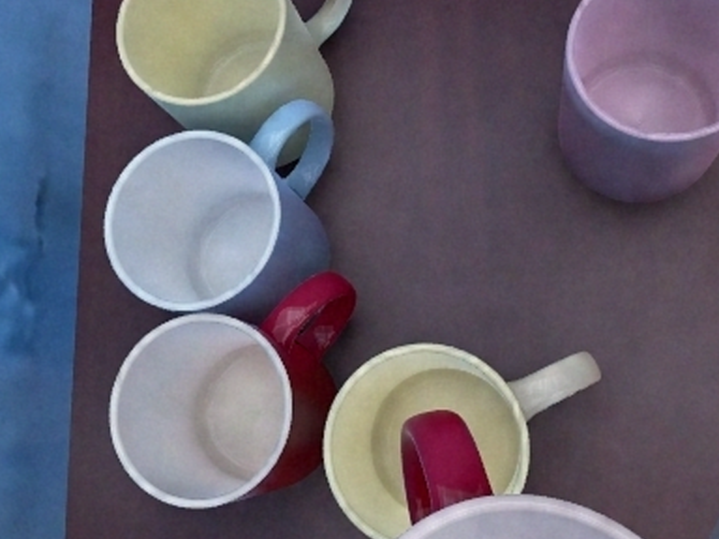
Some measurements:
How far away from the viewer does the pink mug at pixel column 671, row 66 sit? Reply in plain English.

Looking through the camera, the pink mug at pixel column 671, row 66 is about 16.4 inches away.

What's the range from the camera to the red mug at pixel column 214, row 444? Reply in plain English.

Relative to the camera, the red mug at pixel column 214, row 444 sits at a depth of 16.8 inches.

Please report the distance between the lens and the light blue mug at pixel column 216, row 212. Reply in plain English.

The light blue mug at pixel column 216, row 212 has a depth from the camera of 17.7 inches.

Report the point-to-point distance between the pink mug at pixel column 671, row 66 and the spot at pixel column 336, row 259. Reply in plain English.

The distance separating the pink mug at pixel column 671, row 66 and the spot at pixel column 336, row 259 is roughly 7.9 inches.

What's the range from the camera to the spot at pixel column 249, row 64? Reply in plain English.

The estimated depth of the spot at pixel column 249, row 64 from the camera is 18.3 inches.

What's the depth of the spot at pixel column 454, row 427 in this frame? Reply in plain English.

From the lens, the spot at pixel column 454, row 427 is about 8.2 inches away.

